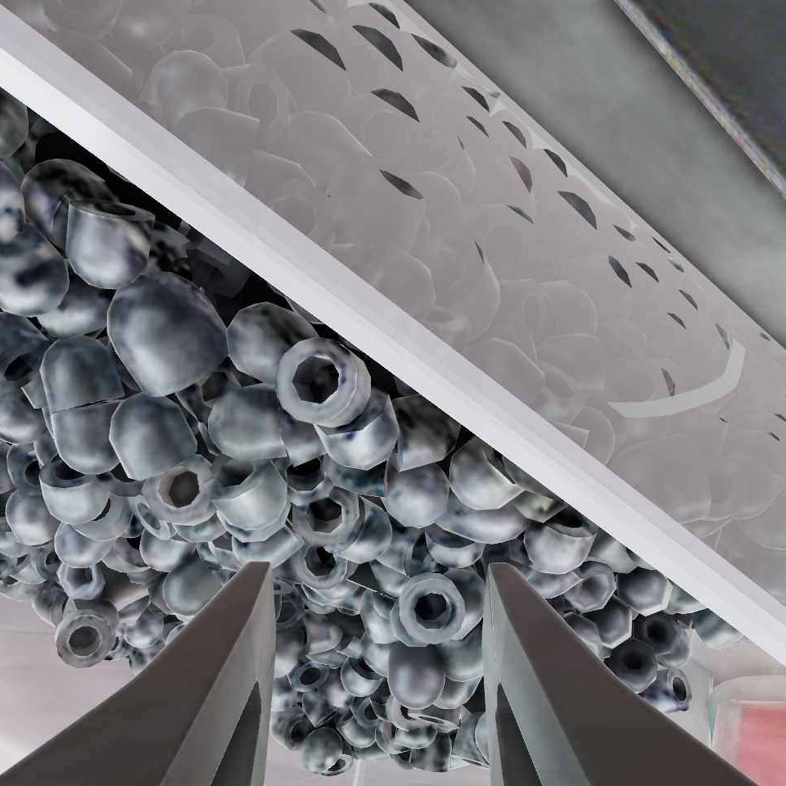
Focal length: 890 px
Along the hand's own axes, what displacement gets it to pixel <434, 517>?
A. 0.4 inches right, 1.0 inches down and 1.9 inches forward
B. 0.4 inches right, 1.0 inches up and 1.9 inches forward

A

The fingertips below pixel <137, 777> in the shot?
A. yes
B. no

B

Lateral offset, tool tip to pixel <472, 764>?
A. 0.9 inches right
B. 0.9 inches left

A

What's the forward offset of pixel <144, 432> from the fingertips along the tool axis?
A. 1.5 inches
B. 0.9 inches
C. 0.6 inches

A

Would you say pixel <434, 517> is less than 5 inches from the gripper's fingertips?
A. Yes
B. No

A

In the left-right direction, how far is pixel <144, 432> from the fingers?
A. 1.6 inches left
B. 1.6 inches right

A

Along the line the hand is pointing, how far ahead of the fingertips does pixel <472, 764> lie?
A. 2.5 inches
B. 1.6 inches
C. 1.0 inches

A

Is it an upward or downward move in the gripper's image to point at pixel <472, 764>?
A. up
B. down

B

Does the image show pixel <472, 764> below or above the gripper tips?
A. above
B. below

B

